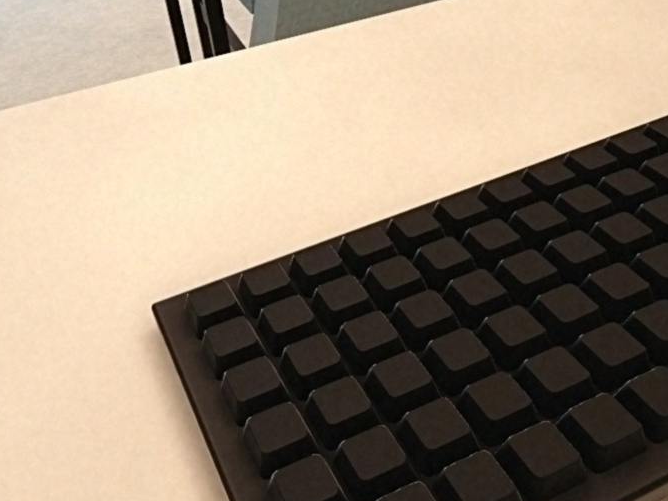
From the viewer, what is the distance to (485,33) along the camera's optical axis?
412 millimetres

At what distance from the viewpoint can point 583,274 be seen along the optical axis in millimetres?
238

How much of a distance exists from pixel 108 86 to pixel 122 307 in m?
0.18

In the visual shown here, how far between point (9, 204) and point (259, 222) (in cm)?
11.7

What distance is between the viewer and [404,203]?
299mm

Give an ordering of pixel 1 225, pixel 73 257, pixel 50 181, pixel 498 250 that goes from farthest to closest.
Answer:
pixel 50 181, pixel 1 225, pixel 73 257, pixel 498 250

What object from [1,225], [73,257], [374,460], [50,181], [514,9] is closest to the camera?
[374,460]

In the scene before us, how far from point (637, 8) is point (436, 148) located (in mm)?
180

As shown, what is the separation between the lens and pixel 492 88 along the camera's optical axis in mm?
365

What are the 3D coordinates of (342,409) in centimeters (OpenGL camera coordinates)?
(0.2, -4.3, -19.9)

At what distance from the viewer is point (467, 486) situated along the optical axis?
7.04 inches

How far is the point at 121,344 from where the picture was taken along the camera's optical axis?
251mm

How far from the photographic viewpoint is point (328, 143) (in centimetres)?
33.9

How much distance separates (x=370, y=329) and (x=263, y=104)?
0.610 feet

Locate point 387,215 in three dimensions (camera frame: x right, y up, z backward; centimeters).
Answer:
(2.1, 1.4, -29.4)

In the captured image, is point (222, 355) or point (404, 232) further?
point (404, 232)

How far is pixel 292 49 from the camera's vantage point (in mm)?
418

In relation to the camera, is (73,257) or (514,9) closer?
(73,257)

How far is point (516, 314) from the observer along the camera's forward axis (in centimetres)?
22.1

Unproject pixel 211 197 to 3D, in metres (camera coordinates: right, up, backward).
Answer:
(-0.053, 0.023, -0.314)

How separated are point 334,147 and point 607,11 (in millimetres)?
196

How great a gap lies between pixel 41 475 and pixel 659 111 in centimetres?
29.3

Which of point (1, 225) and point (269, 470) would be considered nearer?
point (269, 470)
